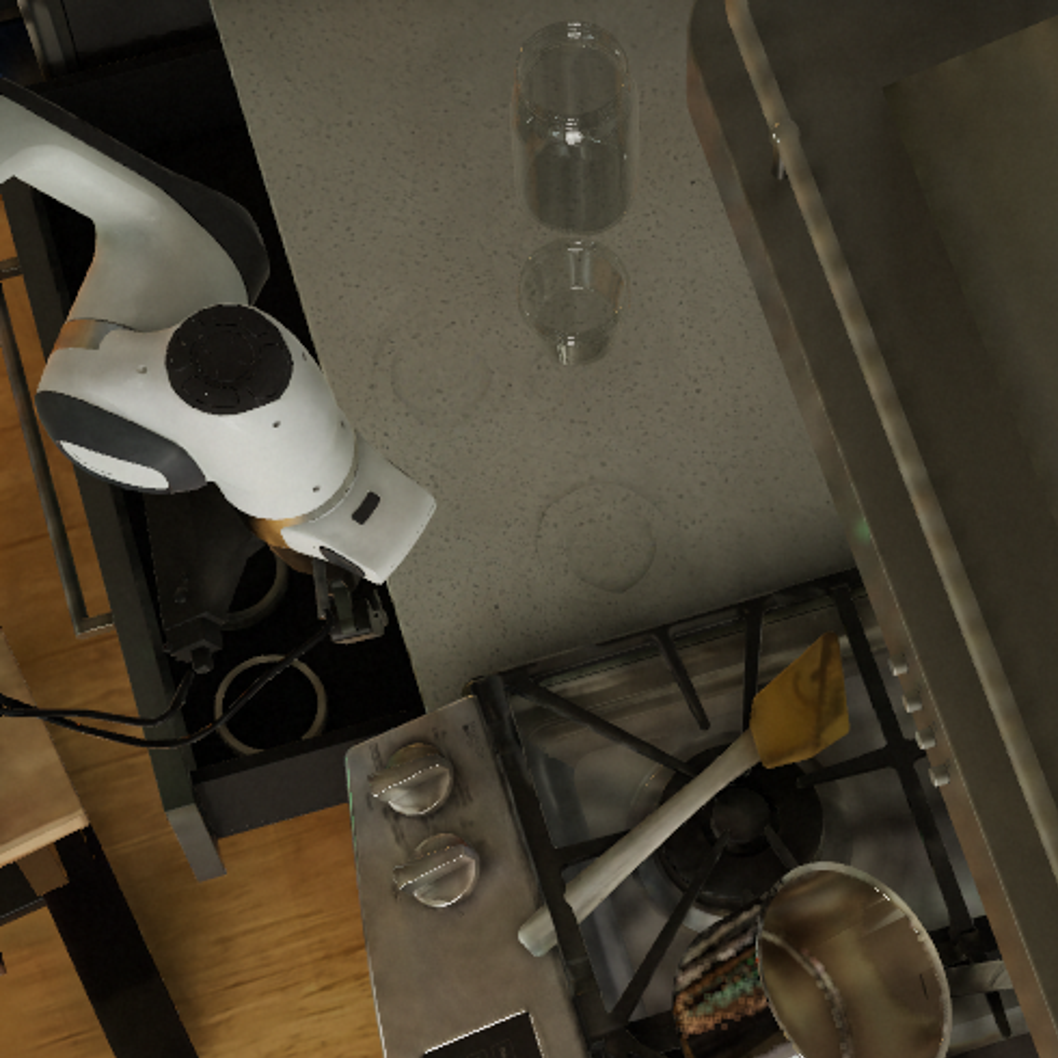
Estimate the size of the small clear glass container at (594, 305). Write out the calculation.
Real size: about 9.5 cm
Edges: (573, 237), (573, 366)
Size in the image = 366 - 237 = 129 px
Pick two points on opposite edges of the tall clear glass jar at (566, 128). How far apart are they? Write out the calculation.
Real size: about 9.3 cm
Edges: (512, 128), (638, 128)
Size in the image = 638 - 512 = 126 px
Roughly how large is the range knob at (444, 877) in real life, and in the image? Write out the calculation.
Real size: about 5.1 cm
Edges: (415, 848), (465, 898)
Size in the image = sqrt((465 - 415)^2 + (898 - 848)^2) = 71 px
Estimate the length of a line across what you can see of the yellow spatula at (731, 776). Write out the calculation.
Real size: about 25.2 cm
Edges: (576, 917), (843, 676)
Size in the image = sqrt((843 - 576)^2 + (917 - 676)^2) = 360 px
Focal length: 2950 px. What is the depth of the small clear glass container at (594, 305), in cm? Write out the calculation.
Depth = focal length * real size / size in the image = 2950 * 9.5 / 129 = 217.2 cm
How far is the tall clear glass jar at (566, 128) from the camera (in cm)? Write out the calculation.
Depth = focal length * real size / size in the image = 2950 * 9.3 / 126 = 217.7 cm
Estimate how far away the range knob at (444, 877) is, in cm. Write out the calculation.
Depth = focal length * real size / size in the image = 2950 * 5.1 / 71 = 211.9 cm
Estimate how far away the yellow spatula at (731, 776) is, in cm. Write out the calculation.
Depth = focal length * real size / size in the image = 2950 * 25.2 / 360 = 206.5 cm
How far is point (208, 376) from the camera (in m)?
1.668
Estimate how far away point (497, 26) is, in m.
2.319
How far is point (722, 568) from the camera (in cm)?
214.5
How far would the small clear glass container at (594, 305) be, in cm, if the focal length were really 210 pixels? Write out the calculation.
Depth = focal length * real size / size in the image = 210 * 9.5 / 129 = 15.5 cm
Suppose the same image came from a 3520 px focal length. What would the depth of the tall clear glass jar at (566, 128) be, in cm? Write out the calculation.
Depth = focal length * real size / size in the image = 3520 * 9.3 / 126 = 259.8 cm
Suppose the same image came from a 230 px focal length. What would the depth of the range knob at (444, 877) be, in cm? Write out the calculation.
Depth = focal length * real size / size in the image = 230 * 5.1 / 71 = 16.5 cm
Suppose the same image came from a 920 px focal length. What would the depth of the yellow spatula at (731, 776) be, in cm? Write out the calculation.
Depth = focal length * real size / size in the image = 920 * 25.2 / 360 = 64.4 cm
